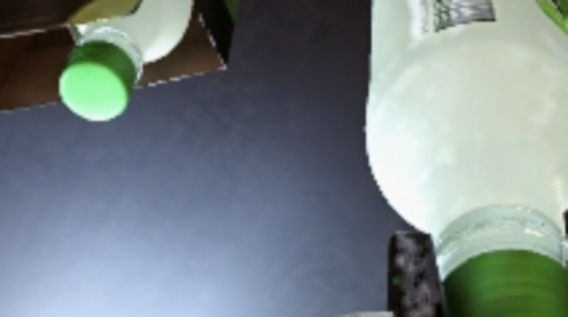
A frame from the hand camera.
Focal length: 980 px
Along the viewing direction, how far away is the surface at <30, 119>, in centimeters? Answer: 57.8cm or so.
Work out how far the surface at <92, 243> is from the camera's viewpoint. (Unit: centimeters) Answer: 62.7cm from the camera.
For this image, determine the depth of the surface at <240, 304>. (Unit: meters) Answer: Looks like 0.648m.
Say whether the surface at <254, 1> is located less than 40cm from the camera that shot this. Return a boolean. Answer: false
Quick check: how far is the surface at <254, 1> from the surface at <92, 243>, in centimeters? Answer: I'd say 20.1cm.
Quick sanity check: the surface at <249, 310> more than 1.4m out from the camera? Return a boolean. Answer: false
